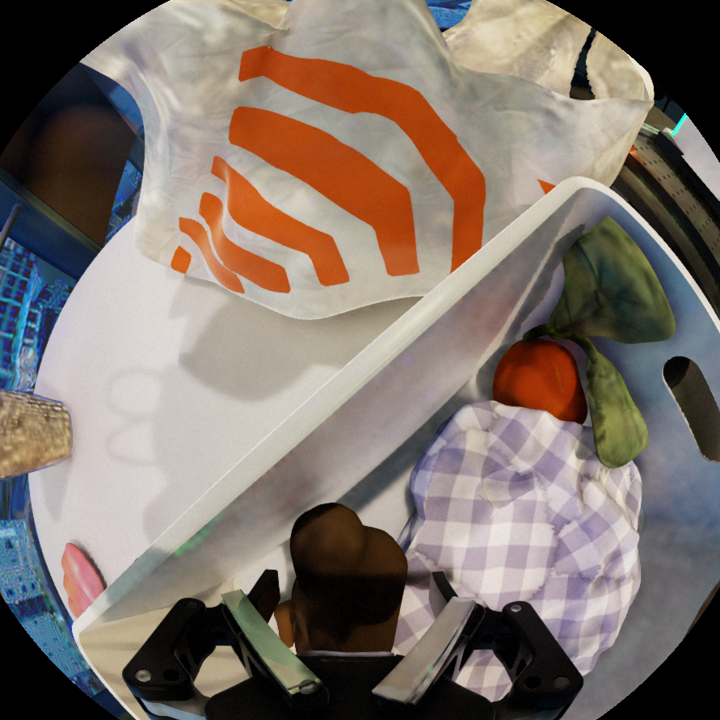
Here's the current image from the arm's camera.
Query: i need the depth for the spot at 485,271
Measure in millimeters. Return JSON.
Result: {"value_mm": 74}
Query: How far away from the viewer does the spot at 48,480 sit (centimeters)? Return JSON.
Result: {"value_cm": 25}
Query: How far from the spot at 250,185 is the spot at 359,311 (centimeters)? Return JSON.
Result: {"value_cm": 15}
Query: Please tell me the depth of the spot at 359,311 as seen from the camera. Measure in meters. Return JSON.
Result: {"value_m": 0.25}
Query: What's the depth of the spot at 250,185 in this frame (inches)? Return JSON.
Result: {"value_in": 5}
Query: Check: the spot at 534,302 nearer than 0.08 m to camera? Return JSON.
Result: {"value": false}
